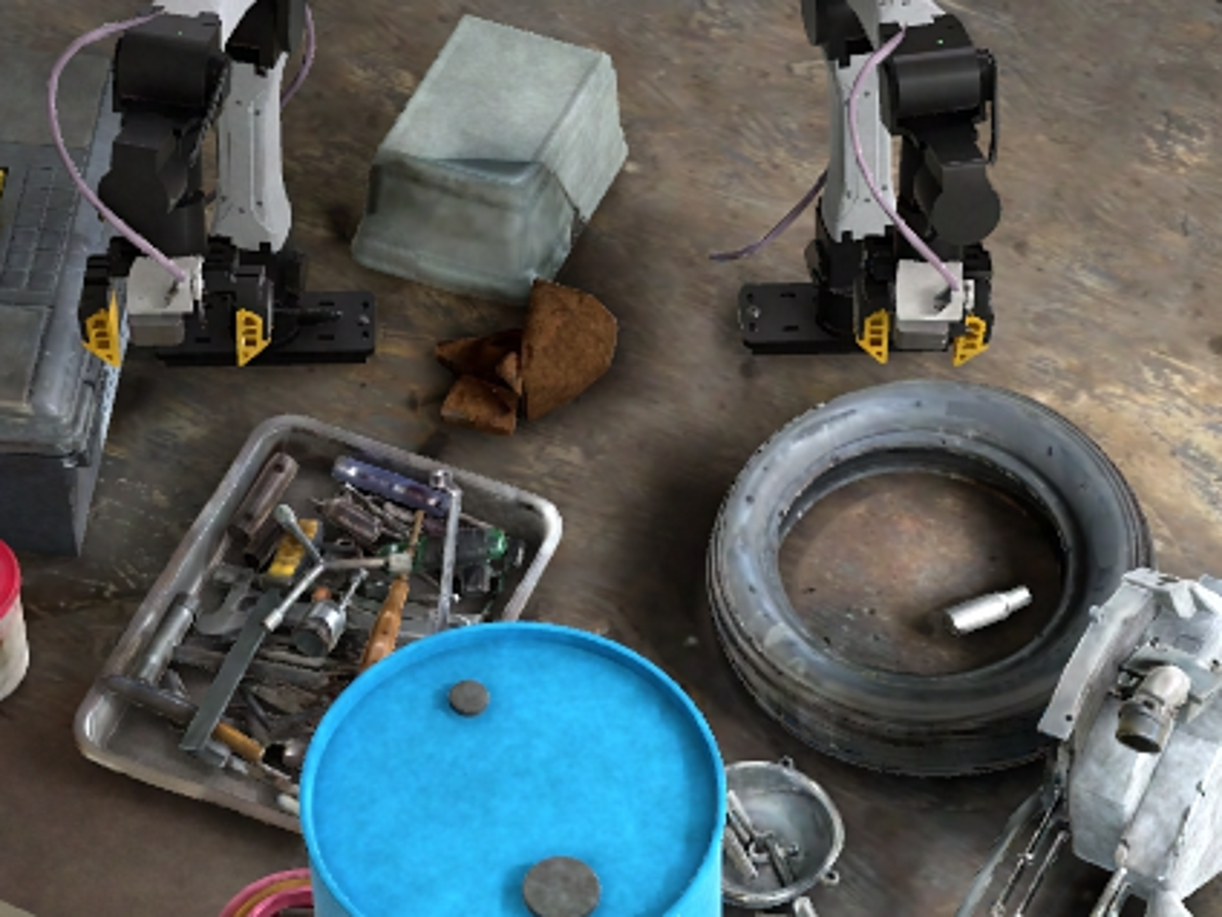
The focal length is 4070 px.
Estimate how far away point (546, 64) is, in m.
3.727
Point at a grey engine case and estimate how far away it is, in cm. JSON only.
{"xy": [1177, 748], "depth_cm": 325.4}
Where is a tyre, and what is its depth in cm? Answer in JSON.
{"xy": [1105, 529], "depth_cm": 352.8}
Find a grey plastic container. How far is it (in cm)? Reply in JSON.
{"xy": [520, 111], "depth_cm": 369.2}
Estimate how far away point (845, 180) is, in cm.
354.3
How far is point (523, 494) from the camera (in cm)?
355.8
